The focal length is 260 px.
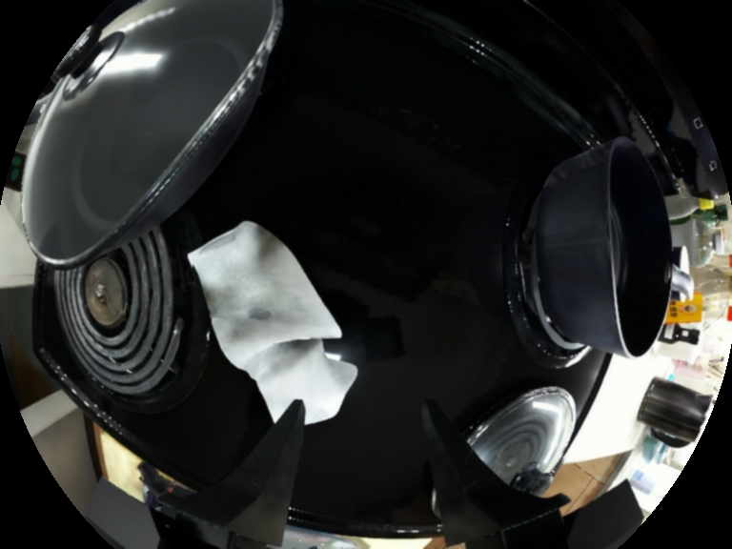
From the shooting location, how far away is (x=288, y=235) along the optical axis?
6.89 inches

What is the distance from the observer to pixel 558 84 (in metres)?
0.180

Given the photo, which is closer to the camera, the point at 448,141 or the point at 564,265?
the point at 564,265

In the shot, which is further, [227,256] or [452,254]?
[452,254]

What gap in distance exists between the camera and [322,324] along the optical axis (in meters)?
0.171

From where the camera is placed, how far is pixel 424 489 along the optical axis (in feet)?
0.647

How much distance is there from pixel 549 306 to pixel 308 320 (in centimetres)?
19.7

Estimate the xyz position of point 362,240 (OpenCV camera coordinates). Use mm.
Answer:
(-2, -24, 182)

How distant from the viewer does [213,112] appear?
0.288ft

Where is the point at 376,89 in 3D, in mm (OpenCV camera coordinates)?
(9, -160, 181)

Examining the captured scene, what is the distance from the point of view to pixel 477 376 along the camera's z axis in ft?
0.657

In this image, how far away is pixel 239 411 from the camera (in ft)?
0.565

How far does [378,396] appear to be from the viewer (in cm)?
18.8

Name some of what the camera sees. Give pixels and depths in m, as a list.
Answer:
- white cloth (243,274): 0.159 m
- dark grey saucepan (616,282): 0.211 m
- glass lid (123,145): 0.073 m

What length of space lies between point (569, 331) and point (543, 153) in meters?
0.184

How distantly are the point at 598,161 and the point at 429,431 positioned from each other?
0.685 feet

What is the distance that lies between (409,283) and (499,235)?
93 mm
